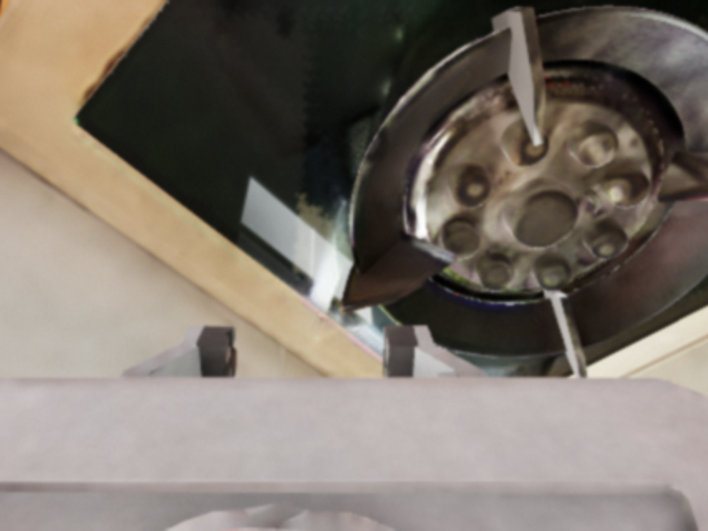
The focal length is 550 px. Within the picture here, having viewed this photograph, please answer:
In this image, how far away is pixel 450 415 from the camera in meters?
0.124

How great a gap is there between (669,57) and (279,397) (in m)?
0.278

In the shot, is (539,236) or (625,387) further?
(539,236)

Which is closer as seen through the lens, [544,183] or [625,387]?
[625,387]

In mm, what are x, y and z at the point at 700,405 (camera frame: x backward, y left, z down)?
(-130, -79, 32)

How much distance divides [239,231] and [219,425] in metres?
0.282

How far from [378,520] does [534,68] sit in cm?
21.7

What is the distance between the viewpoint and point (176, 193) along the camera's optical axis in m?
0.368

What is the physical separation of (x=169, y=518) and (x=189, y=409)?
29 mm

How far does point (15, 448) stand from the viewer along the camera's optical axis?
11.0 cm

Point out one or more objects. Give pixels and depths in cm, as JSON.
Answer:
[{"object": "pan support", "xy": [524, 42], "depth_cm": 24.7}]

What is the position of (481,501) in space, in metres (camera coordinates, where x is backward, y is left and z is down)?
(-0.104, -0.024, 0.044)

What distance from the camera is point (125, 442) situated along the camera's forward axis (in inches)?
4.44

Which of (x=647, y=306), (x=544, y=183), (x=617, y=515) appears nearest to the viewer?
(x=617, y=515)

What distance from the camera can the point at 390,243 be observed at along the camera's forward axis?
36.4cm

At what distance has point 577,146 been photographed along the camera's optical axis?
33.0 centimetres

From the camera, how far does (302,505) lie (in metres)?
0.102

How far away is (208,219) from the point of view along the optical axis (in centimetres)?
38.2
